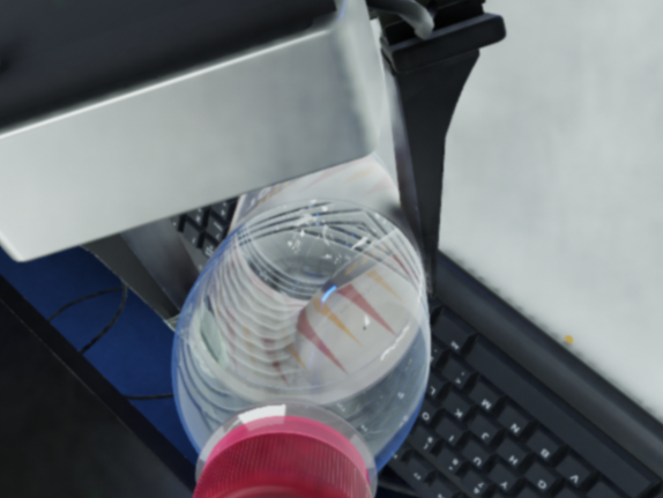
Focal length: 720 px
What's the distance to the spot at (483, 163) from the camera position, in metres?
0.331
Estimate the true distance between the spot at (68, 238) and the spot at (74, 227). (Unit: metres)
0.003
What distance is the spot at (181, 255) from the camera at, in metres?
0.224
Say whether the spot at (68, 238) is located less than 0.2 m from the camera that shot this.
Yes.
